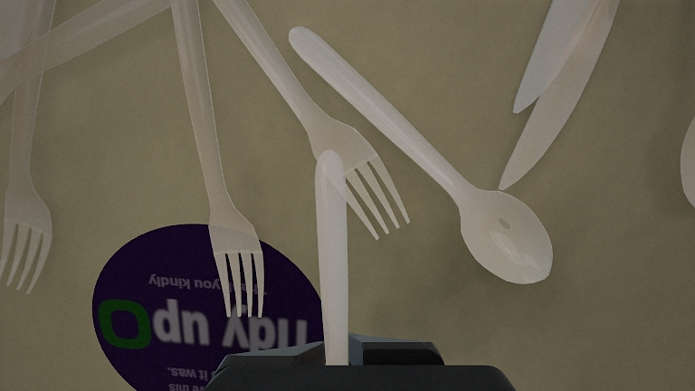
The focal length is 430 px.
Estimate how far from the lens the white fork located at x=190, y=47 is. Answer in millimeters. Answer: 162 millimetres
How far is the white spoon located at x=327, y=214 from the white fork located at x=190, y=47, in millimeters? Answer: 83 millimetres
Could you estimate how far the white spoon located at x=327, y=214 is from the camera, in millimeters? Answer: 151 millimetres
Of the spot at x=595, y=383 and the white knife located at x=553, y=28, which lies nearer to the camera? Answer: the white knife located at x=553, y=28
